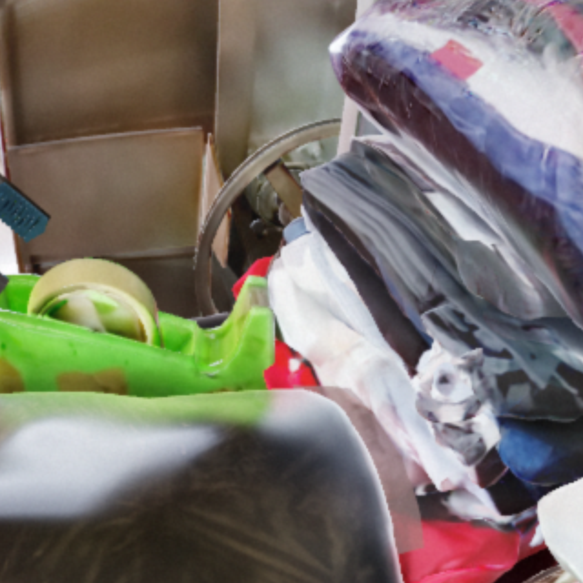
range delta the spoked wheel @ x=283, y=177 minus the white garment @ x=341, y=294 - 27 centimeters
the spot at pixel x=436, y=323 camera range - 28 centimeters
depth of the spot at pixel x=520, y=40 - 23 centimeters
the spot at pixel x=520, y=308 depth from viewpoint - 25 centimeters
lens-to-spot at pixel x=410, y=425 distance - 31 centimeters
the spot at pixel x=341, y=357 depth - 36 centimeters
